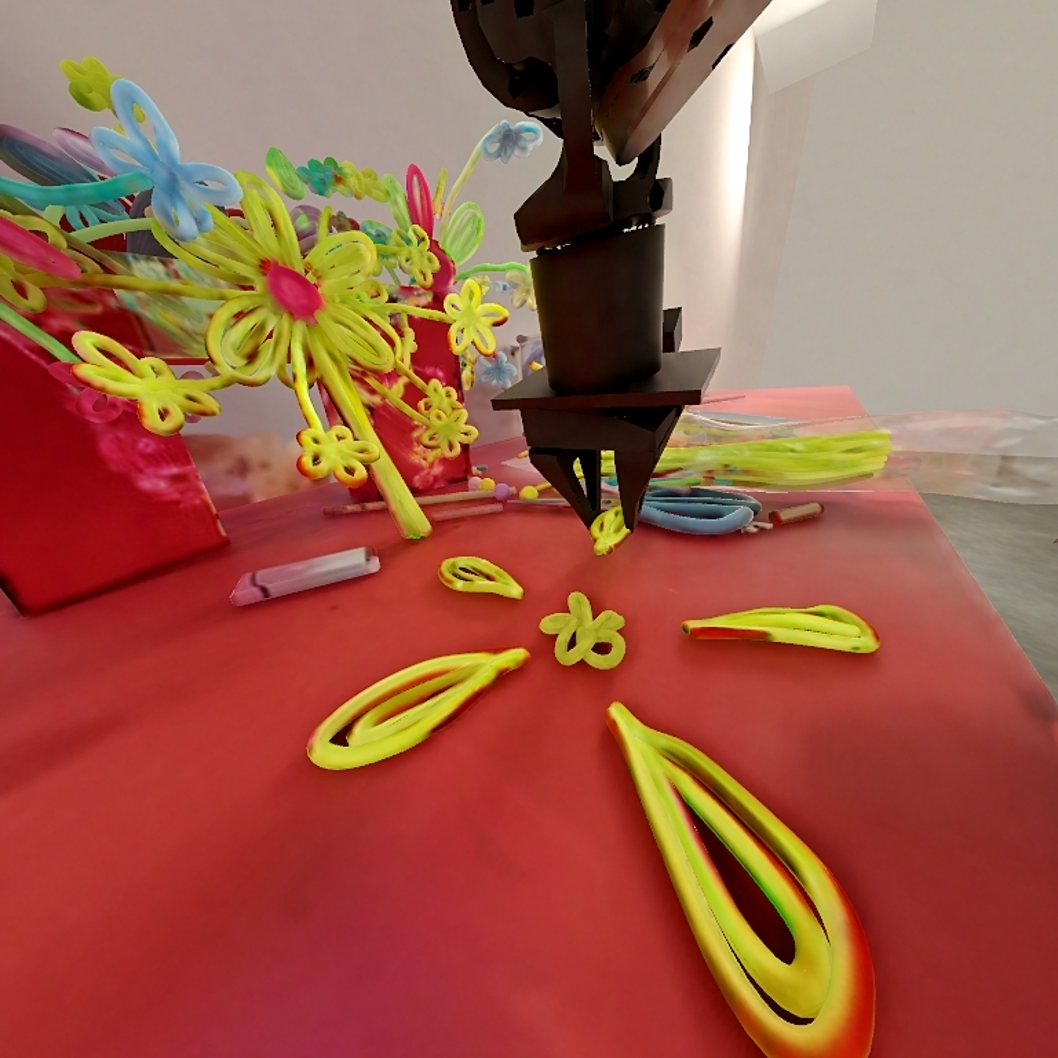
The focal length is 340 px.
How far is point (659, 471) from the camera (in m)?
0.322
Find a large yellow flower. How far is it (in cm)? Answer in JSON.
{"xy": [307, 310], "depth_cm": 23.2}
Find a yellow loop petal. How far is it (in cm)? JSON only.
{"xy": [608, 540], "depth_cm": 20.5}
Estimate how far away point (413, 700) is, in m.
0.132
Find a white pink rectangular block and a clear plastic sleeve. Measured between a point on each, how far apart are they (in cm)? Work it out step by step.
White pink rectangular block: at (285, 582), depth ≈ 21.3 cm
Clear plastic sleeve: at (976, 447), depth ≈ 22.6 cm
Difference in the image plane ≈ 45.8 cm
Depth difference = 22.6 - 21.3 = 1.3 cm
Distance = √(difference in the image plane² + depth difference²) = √(45.8² + 1.3²) = 45.8 cm
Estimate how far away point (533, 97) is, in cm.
10.9
